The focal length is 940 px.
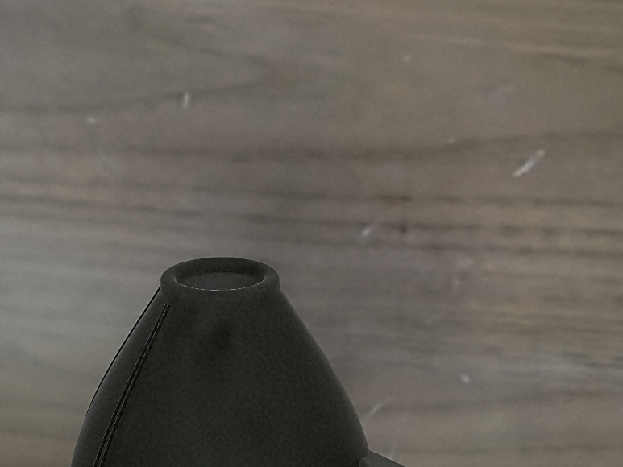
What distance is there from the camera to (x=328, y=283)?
0.746 feet

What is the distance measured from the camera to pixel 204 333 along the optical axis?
5.53 inches

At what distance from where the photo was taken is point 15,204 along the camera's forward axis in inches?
8.62

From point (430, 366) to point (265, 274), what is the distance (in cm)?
9.3

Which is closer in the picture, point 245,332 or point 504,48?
point 245,332

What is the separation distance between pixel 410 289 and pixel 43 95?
0.098 m

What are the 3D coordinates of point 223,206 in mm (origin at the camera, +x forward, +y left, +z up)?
(223, 21, 6)

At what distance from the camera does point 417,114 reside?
0.223 meters

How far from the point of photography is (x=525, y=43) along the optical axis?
22.3 cm

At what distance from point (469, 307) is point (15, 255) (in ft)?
0.361

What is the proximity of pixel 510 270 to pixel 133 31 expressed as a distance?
0.107m

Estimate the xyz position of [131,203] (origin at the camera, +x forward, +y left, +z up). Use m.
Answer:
(0.221, 0.043, 0.007)

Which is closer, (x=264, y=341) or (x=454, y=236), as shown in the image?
(x=264, y=341)

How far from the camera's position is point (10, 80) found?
0.215m

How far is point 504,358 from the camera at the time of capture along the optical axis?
0.766 feet

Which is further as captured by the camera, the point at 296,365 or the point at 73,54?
the point at 73,54

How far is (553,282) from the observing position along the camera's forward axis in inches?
9.12

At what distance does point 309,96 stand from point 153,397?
0.333 ft

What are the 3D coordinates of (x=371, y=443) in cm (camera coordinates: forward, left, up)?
(23.4, -1.5, -5.2)

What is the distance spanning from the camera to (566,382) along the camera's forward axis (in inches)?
9.27

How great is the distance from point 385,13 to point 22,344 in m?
0.117
